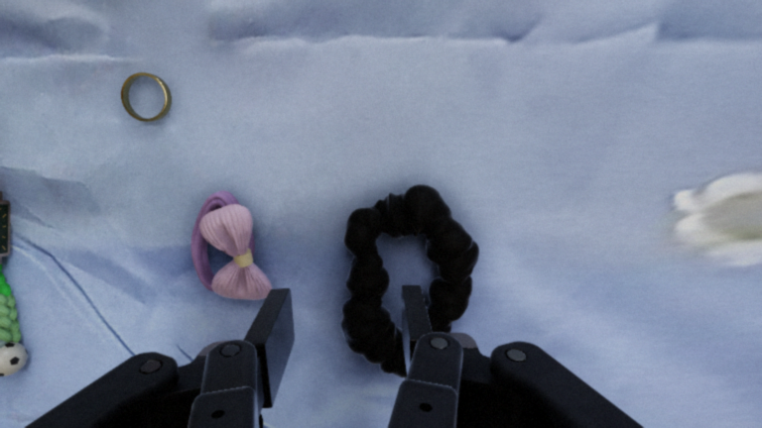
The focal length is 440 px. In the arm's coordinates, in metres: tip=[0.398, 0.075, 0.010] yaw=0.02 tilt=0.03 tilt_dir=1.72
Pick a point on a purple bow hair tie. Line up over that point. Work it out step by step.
Purple bow hair tie: pixel (238, 282)
Where the gripper would land: (354, 263)
Offset right in the picture: about -0.055 m
Offset up in the picture: about -0.009 m
Picture right, in the arm's axes = (cos(yaw), sin(yaw)) = (cos(0.02), sin(0.02)) = (1.000, 0.020)
Picture up, in the arm's axes = (-sin(yaw), cos(yaw)) = (-0.020, 1.000)
Move = offset right * picture right + offset up * picture up = -0.055 * (1.000, 0.020) + (-0.009) * (-0.020, 1.000) = (-0.055, -0.010) m
Target = tip + move = (0.398, 0.075) + (-0.055, -0.010) = (0.343, 0.065) m
Distance to move = sqrt((-0.055)^2 + (-0.010)^2) = 0.056 m
Lined up before the move (within 0.02 m)? 0.056 >= 0.02, so no
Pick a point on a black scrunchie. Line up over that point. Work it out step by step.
Black scrunchie: pixel (371, 343)
Where the gripper would land: (354, 263)
Offset right in the picture: about 0.007 m
Offset up in the picture: about -0.035 m
Picture right, in the arm's axes = (cos(yaw), sin(yaw)) = (cos(0.02), sin(0.02)) = (1.000, 0.020)
Picture up, in the arm's axes = (-sin(yaw), cos(yaw)) = (-0.020, 1.000)
Move = offset right * picture right + offset up * picture up = 0.007 * (1.000, 0.020) + (-0.035) * (-0.020, 1.000) = (0.008, -0.035) m
Target = tip + move = (0.398, 0.075) + (0.008, -0.035) = (0.406, 0.040) m
Distance to move = sqrt(0.008^2 + (-0.035)^2) = 0.036 m
Lined up before the move (within 0.02 m)? 0.036 >= 0.02, so no
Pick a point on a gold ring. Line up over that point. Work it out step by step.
Gold ring: pixel (126, 100)
Where the gripper would land: (354, 263)
Offset right in the picture: about -0.107 m
Offset up in the picture: about 0.077 m
Picture right, in the arm's axes = (cos(yaw), sin(yaw)) = (cos(0.02), sin(0.02)) = (1.000, 0.020)
Picture up, in the arm's axes = (-sin(yaw), cos(yaw)) = (-0.020, 1.000)
Move = offset right * picture right + offset up * picture up = -0.107 * (1.000, 0.020) + 0.077 * (-0.020, 1.000) = (-0.109, 0.075) m
Target = tip + move = (0.398, 0.075) + (-0.109, 0.075) = (0.289, 0.150) m
Distance to move = sqrt((-0.109)^2 + 0.075^2) = 0.132 m
Lined up before the move (within 0.02 m)? 0.132 >= 0.02, so no
